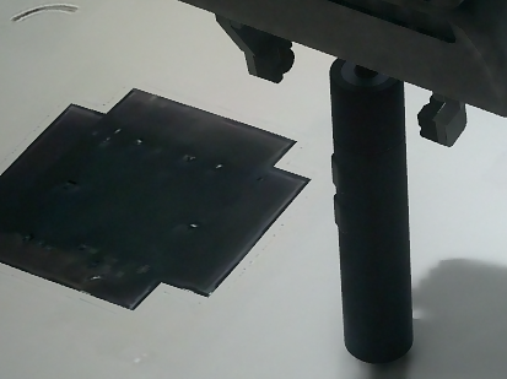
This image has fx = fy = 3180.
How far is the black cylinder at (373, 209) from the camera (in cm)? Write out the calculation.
Actual size ≈ 3.5 cm
Edge pixels: (334, 211), (408, 209)
Size in pixels = √((408 - 334)² + (211 - 209)²) = 74 px
Depth = focal length × actual size / size in pixels = 3180 × 3.5 / 74 = 150.4 cm
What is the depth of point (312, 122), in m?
1.69
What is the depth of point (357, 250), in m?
1.50
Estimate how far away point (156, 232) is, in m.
1.63
